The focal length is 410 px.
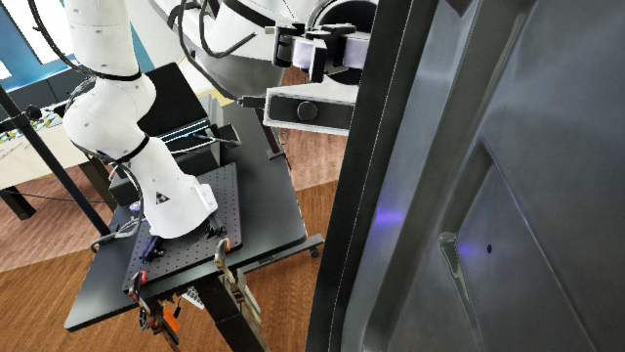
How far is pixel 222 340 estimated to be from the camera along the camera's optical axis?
1.82m

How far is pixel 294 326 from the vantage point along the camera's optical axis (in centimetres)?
176.4

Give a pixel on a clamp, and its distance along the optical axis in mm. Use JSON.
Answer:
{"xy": [240, 283], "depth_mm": 952}

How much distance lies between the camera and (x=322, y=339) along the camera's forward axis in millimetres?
367

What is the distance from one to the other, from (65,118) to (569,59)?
34.82 inches

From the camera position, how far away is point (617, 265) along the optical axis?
95 mm

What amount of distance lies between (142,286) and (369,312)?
828 mm

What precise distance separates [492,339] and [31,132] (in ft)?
3.94

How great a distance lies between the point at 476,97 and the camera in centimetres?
18.2

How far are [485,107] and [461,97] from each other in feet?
0.04

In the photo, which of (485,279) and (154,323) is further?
(154,323)

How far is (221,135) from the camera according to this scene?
134.5 centimetres

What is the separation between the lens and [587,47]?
11.7 centimetres

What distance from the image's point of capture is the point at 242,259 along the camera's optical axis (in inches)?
36.69

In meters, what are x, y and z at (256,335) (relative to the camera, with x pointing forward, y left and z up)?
(1.168, 0.161, -0.458)

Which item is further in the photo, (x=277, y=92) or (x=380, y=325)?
(x=277, y=92)

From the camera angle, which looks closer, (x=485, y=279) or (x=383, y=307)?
(x=485, y=279)

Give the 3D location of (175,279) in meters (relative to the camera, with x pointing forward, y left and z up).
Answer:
(0.952, 0.321, -0.241)
